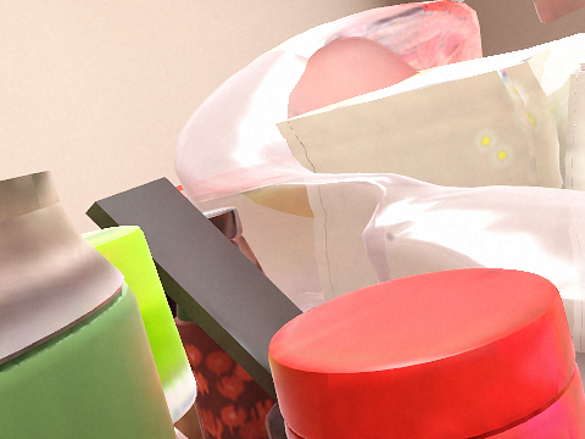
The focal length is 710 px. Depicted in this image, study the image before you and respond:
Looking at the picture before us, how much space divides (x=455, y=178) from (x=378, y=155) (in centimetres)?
4.1

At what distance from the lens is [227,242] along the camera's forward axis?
0.196m

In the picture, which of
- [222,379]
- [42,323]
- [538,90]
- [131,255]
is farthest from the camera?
[538,90]

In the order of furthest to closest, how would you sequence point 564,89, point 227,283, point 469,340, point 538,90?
1. point 564,89
2. point 538,90
3. point 227,283
4. point 469,340

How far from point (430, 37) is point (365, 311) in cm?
38.2

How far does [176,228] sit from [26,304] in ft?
0.418

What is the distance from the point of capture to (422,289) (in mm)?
125

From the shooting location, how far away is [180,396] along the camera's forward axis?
4.93 inches

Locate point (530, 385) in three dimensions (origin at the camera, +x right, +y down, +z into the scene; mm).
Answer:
(32, 22, 95)

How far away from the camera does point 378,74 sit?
48.4cm

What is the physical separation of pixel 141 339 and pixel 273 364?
0.156 ft

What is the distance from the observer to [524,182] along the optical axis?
30.7cm

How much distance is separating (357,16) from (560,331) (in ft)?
1.297

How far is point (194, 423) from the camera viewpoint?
247 mm

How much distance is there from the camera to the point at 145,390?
0.201 ft

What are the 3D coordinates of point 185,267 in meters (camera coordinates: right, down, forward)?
(-0.025, 0.011, 0.166)

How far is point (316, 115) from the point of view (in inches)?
14.35

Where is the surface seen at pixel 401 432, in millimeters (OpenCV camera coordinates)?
(14, 28, 94)

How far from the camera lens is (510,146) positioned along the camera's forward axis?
30.8cm

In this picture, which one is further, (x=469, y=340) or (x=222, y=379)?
(x=222, y=379)

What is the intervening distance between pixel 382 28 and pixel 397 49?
1.7 centimetres

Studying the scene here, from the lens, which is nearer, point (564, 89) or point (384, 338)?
point (384, 338)

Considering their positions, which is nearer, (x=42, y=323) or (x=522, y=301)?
(x=42, y=323)
